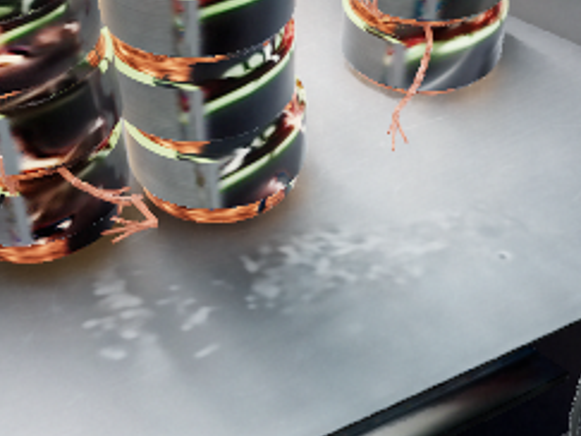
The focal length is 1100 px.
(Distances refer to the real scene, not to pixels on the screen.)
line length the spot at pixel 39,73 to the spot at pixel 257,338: 18.7 cm
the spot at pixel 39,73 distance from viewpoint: 55.3 cm
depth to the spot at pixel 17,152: 57.3 cm
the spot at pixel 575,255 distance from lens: 65.8 cm
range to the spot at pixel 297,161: 67.2 cm
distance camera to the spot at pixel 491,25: 75.0 cm
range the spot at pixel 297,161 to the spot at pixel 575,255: 16.8 cm
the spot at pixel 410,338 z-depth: 61.1 cm
